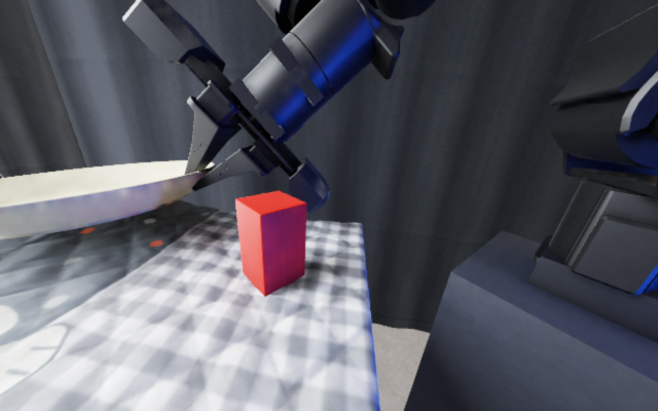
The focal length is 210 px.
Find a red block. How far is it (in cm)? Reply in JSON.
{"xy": [268, 229], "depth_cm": 11.4}
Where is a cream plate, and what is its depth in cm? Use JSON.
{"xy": [79, 203], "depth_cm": 12.4}
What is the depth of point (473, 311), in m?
0.160
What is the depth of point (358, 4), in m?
0.142
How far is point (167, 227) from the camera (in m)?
0.200
